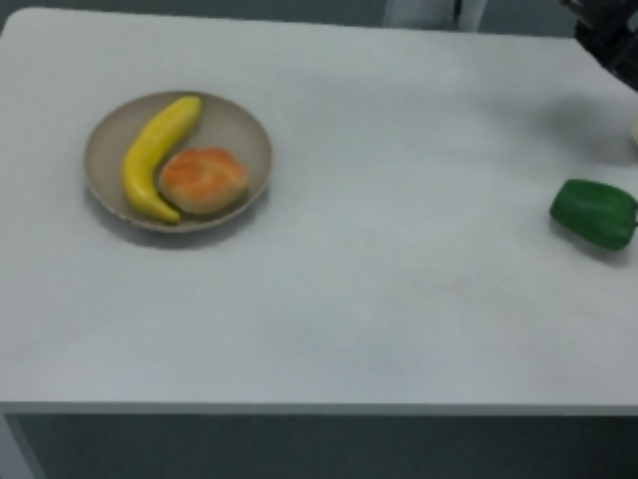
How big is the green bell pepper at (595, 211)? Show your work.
Real size ≈ 9.2 cm
Edge pixels: (558, 193), (633, 230)
Size in the image = sqrt((633 - 558)^2 + (230 - 193)^2) = 84 px
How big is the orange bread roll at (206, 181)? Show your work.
Real size ≈ 10.3 cm
Edge pixels: (159, 181), (250, 181)
Size in the image = 250 - 159 = 91 px
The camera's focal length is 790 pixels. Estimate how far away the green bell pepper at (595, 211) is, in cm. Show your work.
Depth = focal length * real size / size in the image = 790 * 9.2 / 84 = 86.5 cm
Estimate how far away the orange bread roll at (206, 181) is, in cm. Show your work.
Depth = focal length * real size / size in the image = 790 * 10.3 / 91 = 89.4 cm
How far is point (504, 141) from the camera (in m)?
1.04
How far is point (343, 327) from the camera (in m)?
0.83
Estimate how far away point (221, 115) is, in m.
1.01
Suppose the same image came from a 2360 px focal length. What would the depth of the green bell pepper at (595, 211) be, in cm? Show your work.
Depth = focal length * real size / size in the image = 2360 * 9.2 / 84 = 258.5 cm
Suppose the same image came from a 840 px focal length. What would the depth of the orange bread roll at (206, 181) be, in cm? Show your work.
Depth = focal length * real size / size in the image = 840 * 10.3 / 91 = 95.1 cm
